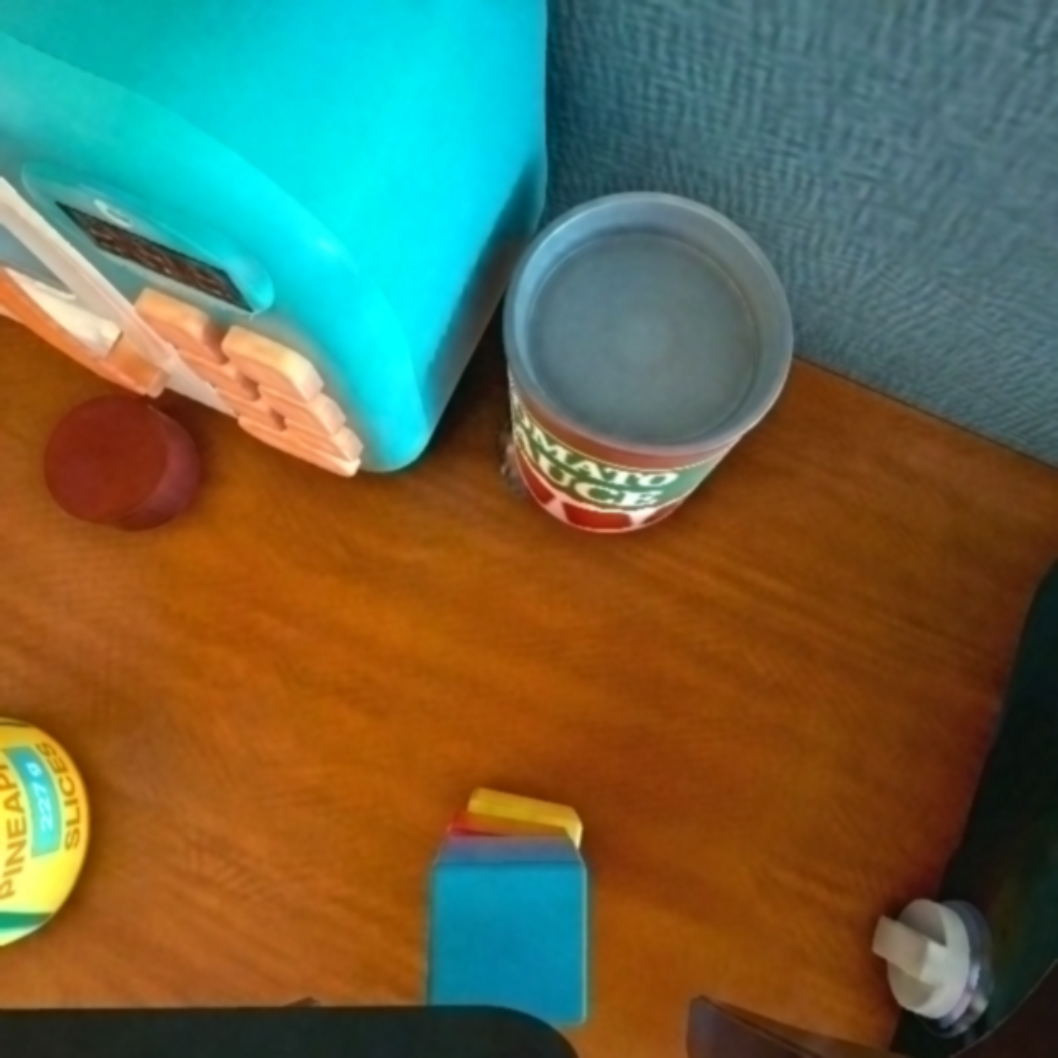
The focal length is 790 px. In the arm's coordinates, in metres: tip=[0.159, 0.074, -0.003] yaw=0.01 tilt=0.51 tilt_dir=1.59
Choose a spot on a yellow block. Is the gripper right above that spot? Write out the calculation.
Yellow block: pixel (501, 805)
Where the gripper would land: (506, 997)
Error right in the picture: about -0.002 m
Error up in the picture: about 0.026 m
Picture right, in the arm's axes = (cos(yaw), sin(yaw)) = (cos(0.01), sin(0.01)) = (1.000, 0.010)
Picture up, in the arm's axes = (-sin(yaw), cos(yaw)) = (-0.010, 1.000)
Move = error right * picture right + error up * picture up = -0.002 * (1.000, 0.010) + 0.026 * (-0.010, 1.000) = (-0.002, 0.026) m
Goal = tip + move = (0.159, 0.074) + (-0.002, 0.026) = (0.157, 0.100) m
Distance to move = sqrt((-0.002)^2 + 0.026^2) = 0.026 m
Lined up (within 0.02 m)? 0.026 >= 0.02, so no
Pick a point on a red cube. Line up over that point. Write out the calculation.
Red cube: pixel (503, 825)
Where the gripper would land: (506, 997)
Error right in the picture: about -0.001 m
Error up in the picture: about 0.024 m
Picture right, in the arm's axes = (cos(yaw), sin(yaw)) = (cos(0.01), sin(0.01)) = (1.000, 0.010)
Picture up, in the arm's axes = (-sin(yaw), cos(yaw)) = (-0.010, 1.000)
Move = error right * picture right + error up * picture up = -0.001 * (1.000, 0.010) + 0.024 * (-0.010, 1.000) = (-0.001, 0.024) m
Goal = tip + move = (0.159, 0.074) + (-0.001, 0.024) = (0.158, 0.098) m
Distance to move = sqrt((-0.001)^2 + 0.024^2) = 0.024 m
Already lined up (within 0.02 m)? 0.024 >= 0.02, so no
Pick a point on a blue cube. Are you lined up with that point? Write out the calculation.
Blue cube: pixel (496, 924)
Where the gripper would land: (506, 997)
Error right in the picture: about -0.002 m
Error up in the picture: about 0.013 m
Picture right, in the arm's axes = (cos(yaw), sin(yaw)) = (cos(0.01), sin(0.01)) = (1.000, 0.010)
Picture up, in the arm's axes = (-sin(yaw), cos(yaw)) = (-0.010, 1.000)
Move = error right * picture right + error up * picture up = -0.002 * (1.000, 0.010) + 0.013 * (-0.010, 1.000) = (-0.002, 0.013) m
Goal = tip + move = (0.159, 0.074) + (-0.002, 0.013) = (0.157, 0.087) m
Distance to move = sqrt((-0.002)^2 + 0.013^2) = 0.013 m
Lined up (within 0.02 m)? 0.013 < 0.02, so yes
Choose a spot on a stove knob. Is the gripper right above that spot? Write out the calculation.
Stove knob: pixel (934, 964)
Where the gripper would land: (506, 997)
Error right in the picture: about 0.112 m
Error up in the picture: about -0.012 m (as if seen from straight overhead; perspective puts the point's pixel above the landing spot)
Picture right, in the arm's axes = (cos(yaw), sin(yaw)) = (cos(0.01), sin(0.01)) = (1.000, 0.010)
Picture up, in the arm's axes = (-sin(yaw), cos(yaw)) = (-0.010, 1.000)
Move = error right * picture right + error up * picture up = 0.112 * (1.000, 0.010) + (-0.012) * (-0.010, 1.000) = (0.112, -0.011) m
Goal = tip + move = (0.159, 0.074) + (0.112, -0.011) = (0.271, 0.063) m
Distance to move = sqrt(0.112^2 + (-0.011)^2) = 0.113 m
Lined up (within 0.02 m)? 0.113 >= 0.02, so no
